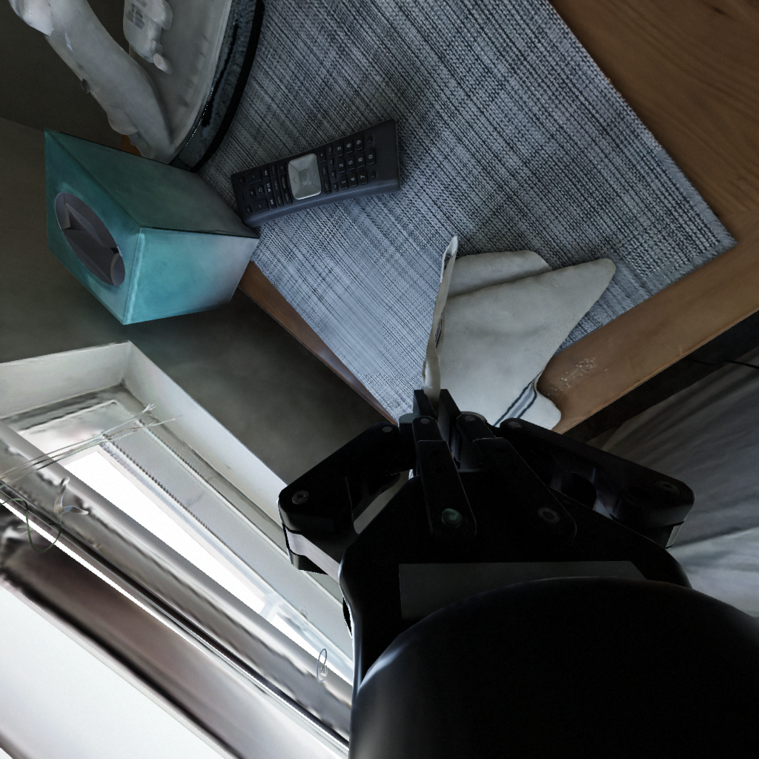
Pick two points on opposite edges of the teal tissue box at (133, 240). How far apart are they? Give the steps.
Real size ~ 16.5 cm
Edges: (112, 313), (158, 161)
Apparent size = sqrt((158 - 112)**2 + (313 - 161)**2) = 159 px
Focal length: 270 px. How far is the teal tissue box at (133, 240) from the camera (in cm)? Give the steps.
Depth = focal length * real size / apparent size = 270 * 16.5 / 159 = 28.0 cm
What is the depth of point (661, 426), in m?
0.47
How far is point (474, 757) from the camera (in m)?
0.03
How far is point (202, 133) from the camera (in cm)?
28.3
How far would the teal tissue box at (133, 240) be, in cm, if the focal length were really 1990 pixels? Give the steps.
Depth = focal length * real size / apparent size = 1990 * 16.5 / 159 = 206.5 cm
